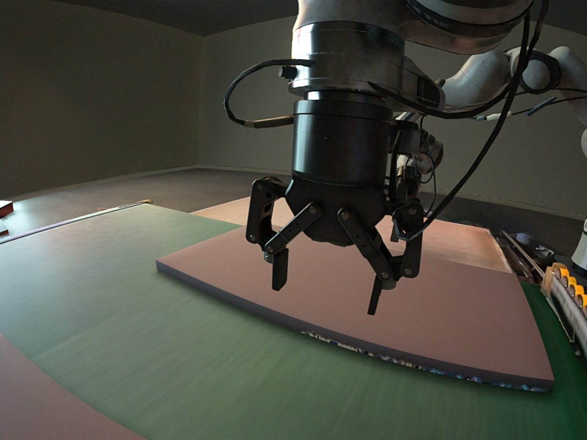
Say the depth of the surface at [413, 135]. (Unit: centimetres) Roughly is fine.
The camera is 25 centimeters from the surface at [413, 135].
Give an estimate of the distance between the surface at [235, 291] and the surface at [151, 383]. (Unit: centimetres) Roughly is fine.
Straight line: 18 centimeters.
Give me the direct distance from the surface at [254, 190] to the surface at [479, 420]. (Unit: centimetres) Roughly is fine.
Looks like 31 centimeters.
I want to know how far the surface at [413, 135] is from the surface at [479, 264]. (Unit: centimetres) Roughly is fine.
Straight line: 58 centimeters.
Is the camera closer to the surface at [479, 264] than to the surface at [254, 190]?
no
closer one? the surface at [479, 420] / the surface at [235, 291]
I'd say the surface at [479, 420].
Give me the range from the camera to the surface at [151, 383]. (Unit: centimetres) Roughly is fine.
23 centimeters or so.
